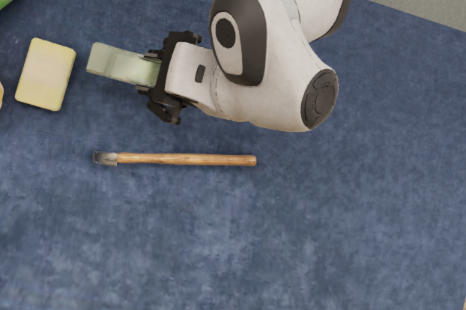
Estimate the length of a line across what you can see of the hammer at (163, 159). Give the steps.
Actual size ~ 29.2 cm
Opposite edges: (92, 157), (256, 163)
Size in pixels = sqrt((256 - 92)**2 + (163 - 157)**2) = 164 px
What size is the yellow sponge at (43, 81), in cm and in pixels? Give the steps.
Actual size ~ 11.2 cm
Opposite edges: (36, 106), (55, 43)
Size in pixels = sqrt((55 - 36)**2 + (106 - 43)**2) = 66 px
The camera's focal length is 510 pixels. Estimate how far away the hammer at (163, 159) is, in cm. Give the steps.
Distance from the camera = focal length * actual size / size in pixels = 510 * 29.2 / 164 = 90.8 cm
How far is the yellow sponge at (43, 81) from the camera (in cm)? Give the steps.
Distance from the camera = focal length * actual size / size in pixels = 510 * 11.2 / 66 = 86.5 cm
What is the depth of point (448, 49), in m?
1.078
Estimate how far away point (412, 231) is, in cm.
106.7
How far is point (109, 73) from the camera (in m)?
0.783
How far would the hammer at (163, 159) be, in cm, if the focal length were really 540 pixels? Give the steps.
Distance from the camera = focal length * actual size / size in pixels = 540 * 29.2 / 164 = 96.1 cm
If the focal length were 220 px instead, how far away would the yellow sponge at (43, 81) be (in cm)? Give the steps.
Distance from the camera = focal length * actual size / size in pixels = 220 * 11.2 / 66 = 37.3 cm
